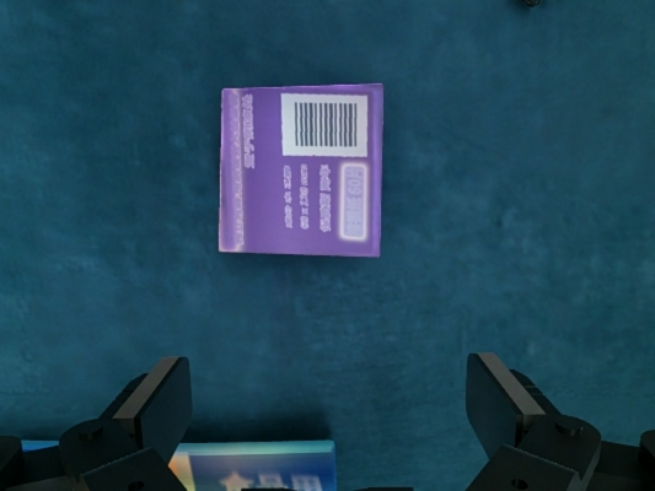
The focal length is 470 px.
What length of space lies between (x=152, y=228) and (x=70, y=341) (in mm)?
78

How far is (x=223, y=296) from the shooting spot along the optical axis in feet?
0.799

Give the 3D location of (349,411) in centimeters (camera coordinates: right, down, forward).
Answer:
(1.2, 9.1, 25.6)

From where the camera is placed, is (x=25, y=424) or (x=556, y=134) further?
(x=25, y=424)

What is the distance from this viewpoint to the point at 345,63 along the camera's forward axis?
0.222 meters

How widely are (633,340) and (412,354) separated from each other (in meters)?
0.116

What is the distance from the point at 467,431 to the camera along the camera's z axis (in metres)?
0.259

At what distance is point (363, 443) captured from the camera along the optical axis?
26.0cm

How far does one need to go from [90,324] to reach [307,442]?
130 millimetres

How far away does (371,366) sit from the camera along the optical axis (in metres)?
0.251

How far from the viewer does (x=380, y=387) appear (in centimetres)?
25.4

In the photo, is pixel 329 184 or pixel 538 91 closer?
pixel 329 184

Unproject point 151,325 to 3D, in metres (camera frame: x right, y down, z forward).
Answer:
(-0.093, 0.043, 0.246)

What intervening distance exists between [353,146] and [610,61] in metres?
0.137

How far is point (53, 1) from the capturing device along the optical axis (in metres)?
0.216

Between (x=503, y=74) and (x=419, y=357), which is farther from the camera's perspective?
(x=419, y=357)

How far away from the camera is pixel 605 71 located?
8.81 inches

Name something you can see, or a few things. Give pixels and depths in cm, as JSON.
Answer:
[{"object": "purple box", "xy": [284, 156], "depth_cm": 18.5}]
